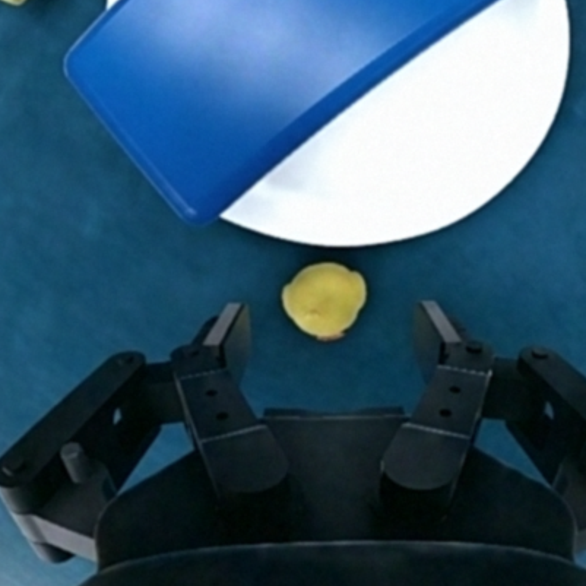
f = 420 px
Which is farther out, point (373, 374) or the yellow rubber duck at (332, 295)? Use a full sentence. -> Between point (373, 374) and the yellow rubber duck at (332, 295), the more distant from the lens is point (373, 374).
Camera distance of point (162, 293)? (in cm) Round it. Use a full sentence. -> Along the camera's viewing axis, point (162, 293) is 20 centimetres out.
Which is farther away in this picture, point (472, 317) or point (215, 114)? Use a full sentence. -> Measured from the camera, the farther of point (472, 317) and point (215, 114) is point (472, 317).
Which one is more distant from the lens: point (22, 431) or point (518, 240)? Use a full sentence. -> Looking at point (22, 431) and point (518, 240), the one further back is point (22, 431).
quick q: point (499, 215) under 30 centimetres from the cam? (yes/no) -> yes
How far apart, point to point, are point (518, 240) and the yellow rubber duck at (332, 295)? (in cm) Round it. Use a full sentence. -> A straight line from point (518, 240) to the yellow rubber duck at (332, 295) would be 10 centimetres long.
